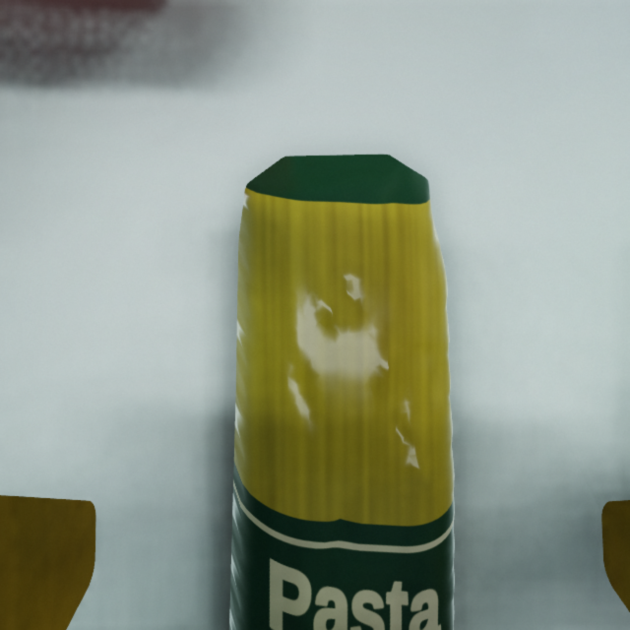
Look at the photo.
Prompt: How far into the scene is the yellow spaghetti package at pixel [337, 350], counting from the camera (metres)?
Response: Estimated at 0.153 metres.

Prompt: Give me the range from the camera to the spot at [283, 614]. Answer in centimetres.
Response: 14.4 centimetres from the camera.

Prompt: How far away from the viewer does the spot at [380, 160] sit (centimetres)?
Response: The depth is 16.8 centimetres.

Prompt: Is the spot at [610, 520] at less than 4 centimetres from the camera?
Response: No

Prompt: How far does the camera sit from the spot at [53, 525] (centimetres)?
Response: 7.1 centimetres from the camera.

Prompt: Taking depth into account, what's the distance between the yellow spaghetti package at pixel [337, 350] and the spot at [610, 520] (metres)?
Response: Approximately 0.088 metres.

